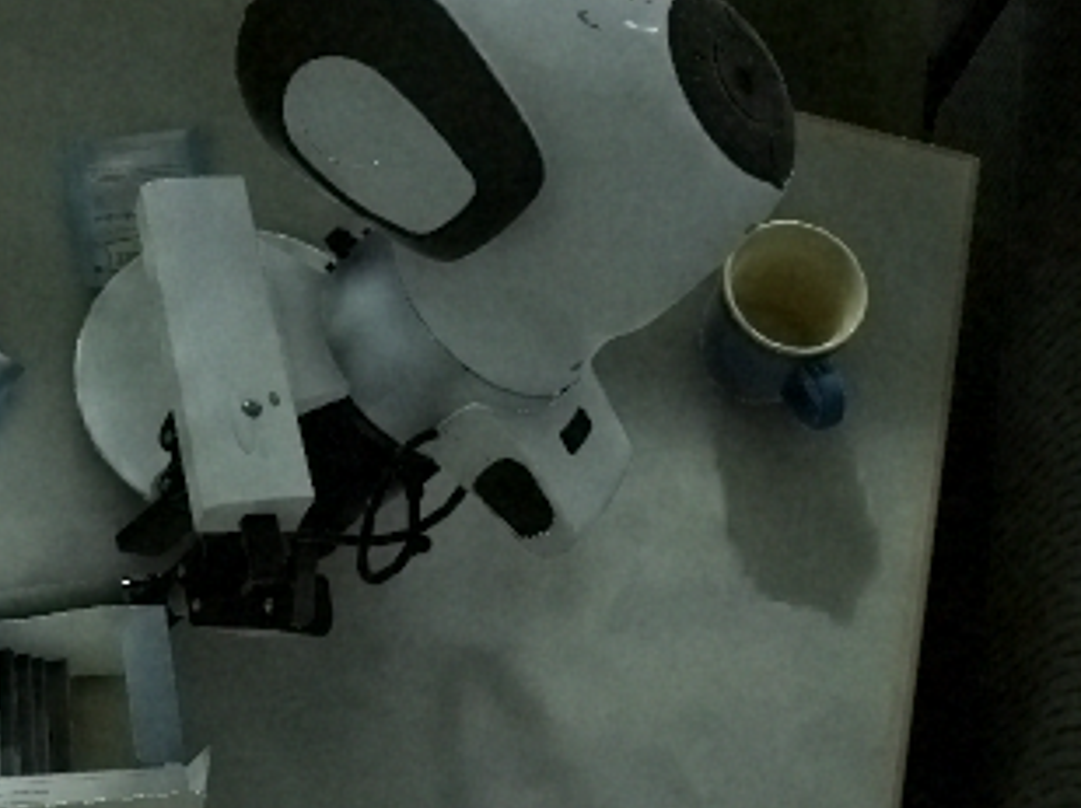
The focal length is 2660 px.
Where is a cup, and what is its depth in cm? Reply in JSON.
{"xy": [785, 306], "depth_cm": 118.0}
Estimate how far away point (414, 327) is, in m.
0.91
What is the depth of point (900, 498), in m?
1.16
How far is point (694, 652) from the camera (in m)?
1.12
